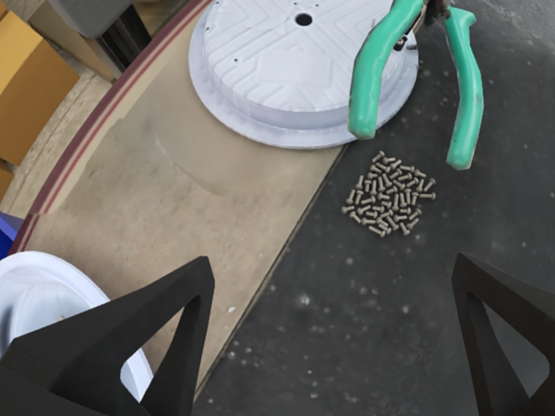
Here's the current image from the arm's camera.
Gripper needs to face the green handled pliers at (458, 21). What's the shift across and up/down in centimeters? Tell me briefly.
Answer: 6.9 centimetres right and 8.7 centimetres up, roughly.
Gripper needs to face the spot at (356, 140). What's the shift across and up/down in centimeters? Tell me briefly.
Answer: 1.8 centimetres right and 0.5 centimetres up, roughly.
Gripper needs to face the spot at (522, 376). What's the shift across and up/down in centimeters? Tell me briefly.
Answer: 14.5 centimetres right and 13.6 centimetres down, roughly.
